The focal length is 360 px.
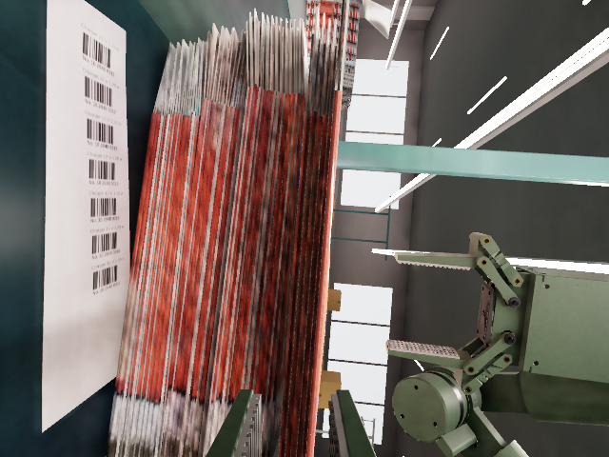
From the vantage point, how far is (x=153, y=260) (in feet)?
0.93

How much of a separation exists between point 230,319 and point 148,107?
0.19 m

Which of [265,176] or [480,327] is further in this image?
[480,327]

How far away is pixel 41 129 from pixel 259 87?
0.475 ft

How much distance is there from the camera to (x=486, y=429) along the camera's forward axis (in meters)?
0.41

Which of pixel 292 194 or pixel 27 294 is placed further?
pixel 292 194

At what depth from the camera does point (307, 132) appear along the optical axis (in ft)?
0.75

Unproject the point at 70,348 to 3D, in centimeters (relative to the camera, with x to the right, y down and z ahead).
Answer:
(-15.0, 7.7, 22.9)

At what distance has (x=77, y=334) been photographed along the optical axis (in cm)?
23.4

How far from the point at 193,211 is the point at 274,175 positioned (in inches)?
2.84

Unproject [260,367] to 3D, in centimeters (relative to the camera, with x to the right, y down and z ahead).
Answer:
(-3.1, 9.7, 24.9)

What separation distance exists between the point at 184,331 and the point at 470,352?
282 millimetres

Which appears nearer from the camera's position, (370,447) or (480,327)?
(370,447)

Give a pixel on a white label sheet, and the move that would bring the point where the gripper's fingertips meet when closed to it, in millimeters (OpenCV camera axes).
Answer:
(95,323), offset (-144, -4, 124)

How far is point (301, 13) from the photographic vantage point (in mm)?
1278

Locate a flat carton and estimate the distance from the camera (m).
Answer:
(297, 337), 0.242 m

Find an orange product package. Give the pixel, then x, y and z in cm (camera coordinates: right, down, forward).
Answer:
(336, 115), at (1.4, -5.0, 15.8)

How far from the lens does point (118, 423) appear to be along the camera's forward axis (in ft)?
0.91

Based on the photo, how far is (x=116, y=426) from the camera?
0.902 feet

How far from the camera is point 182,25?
358 millimetres
